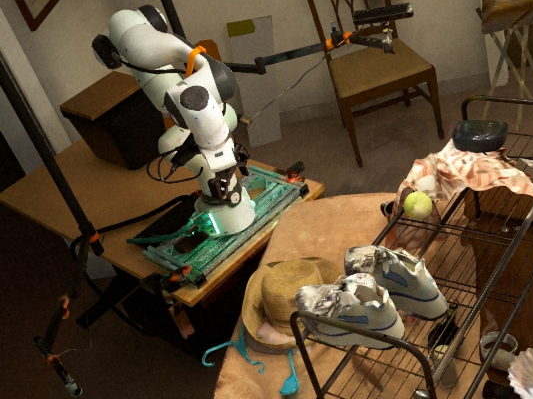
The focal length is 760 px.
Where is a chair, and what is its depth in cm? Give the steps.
Location: (369, 66)
Edge pixels: (338, 106), (435, 73)
Size in the image = √((435 - 338)² + (106 - 73)²) = 102 px
Physical size ≈ 49.8 cm
Distance = focal length · physical size / size in the image = 760 · 49.8 / 102 = 371.1 cm
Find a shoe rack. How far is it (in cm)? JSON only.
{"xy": [446, 357], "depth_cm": 137.1}
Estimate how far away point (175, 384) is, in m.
2.993
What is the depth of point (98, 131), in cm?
279.5
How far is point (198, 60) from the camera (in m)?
1.877
